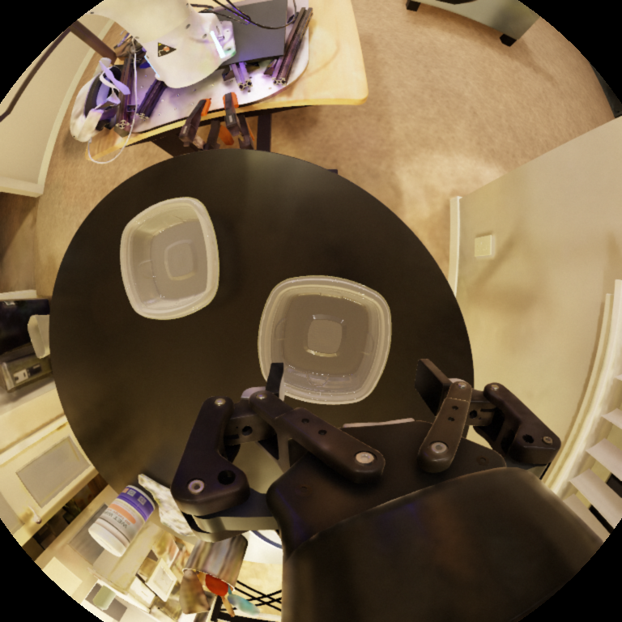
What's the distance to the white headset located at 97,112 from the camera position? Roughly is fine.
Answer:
11 in
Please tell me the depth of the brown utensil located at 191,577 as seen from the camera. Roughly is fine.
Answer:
11 in
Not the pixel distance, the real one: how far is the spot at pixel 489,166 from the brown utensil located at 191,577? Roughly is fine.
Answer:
75 in
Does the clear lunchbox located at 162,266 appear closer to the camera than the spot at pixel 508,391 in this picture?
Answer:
nope
